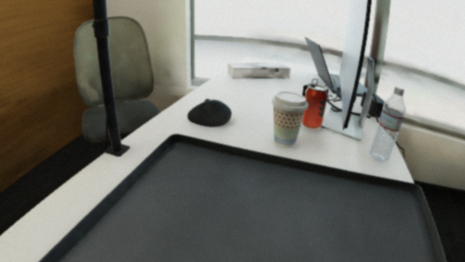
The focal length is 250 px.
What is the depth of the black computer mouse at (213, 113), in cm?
72.0
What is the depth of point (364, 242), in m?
0.33
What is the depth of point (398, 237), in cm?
32.0
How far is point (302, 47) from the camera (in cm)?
159.5
